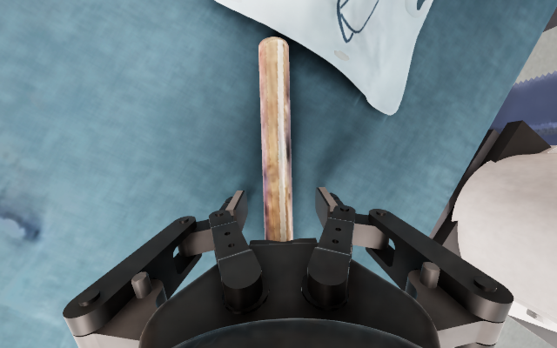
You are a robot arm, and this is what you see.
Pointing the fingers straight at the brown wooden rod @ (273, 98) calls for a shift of 0.2 in to the left and 3.1 in up.
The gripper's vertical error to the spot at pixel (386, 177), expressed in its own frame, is 0.4 in up.
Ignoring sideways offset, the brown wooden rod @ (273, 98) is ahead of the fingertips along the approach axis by 0.3 in.
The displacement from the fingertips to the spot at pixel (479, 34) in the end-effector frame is 7.8 in to the right, 5.7 in up and 3.0 in forward.
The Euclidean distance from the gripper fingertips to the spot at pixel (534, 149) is 10.5 in.
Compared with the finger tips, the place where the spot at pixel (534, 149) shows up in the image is higher.
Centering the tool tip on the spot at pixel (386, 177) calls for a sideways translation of 4.1 in to the right.
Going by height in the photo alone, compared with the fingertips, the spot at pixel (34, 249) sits lower.
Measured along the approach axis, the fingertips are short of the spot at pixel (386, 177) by 1.3 in.
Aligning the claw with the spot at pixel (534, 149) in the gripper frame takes 10.3 in to the right and 1.4 in up.
